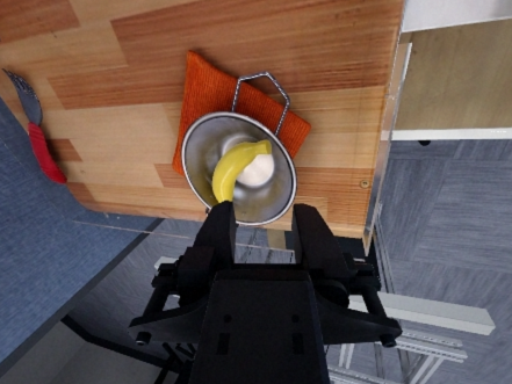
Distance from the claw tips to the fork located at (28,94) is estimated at 12 in.
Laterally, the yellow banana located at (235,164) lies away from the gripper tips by 1 in left.
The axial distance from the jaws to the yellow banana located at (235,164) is 2 in.
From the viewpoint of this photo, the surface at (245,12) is 5 in away.
